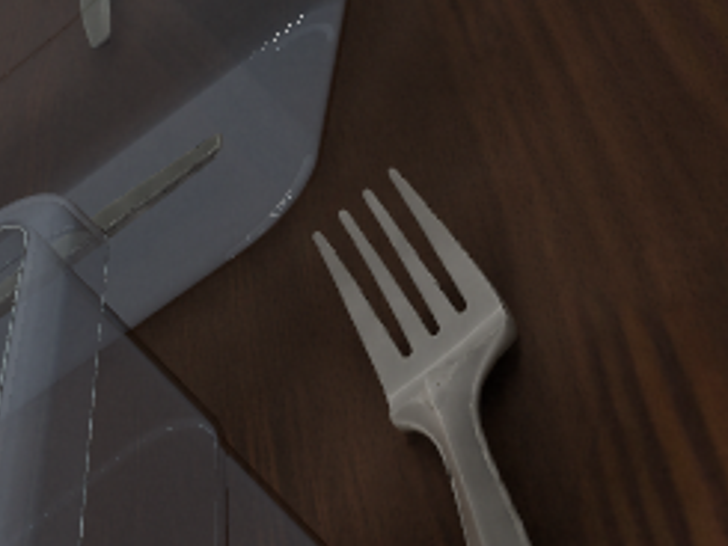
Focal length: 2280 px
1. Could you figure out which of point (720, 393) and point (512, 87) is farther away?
Probably point (512, 87).
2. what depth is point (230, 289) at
Somewhere near 491 millimetres.
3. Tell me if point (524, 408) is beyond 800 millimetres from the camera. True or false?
False
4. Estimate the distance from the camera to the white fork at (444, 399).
The depth is 362 millimetres.
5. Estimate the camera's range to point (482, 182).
It's about 438 millimetres away.
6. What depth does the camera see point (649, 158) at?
That's 396 millimetres.
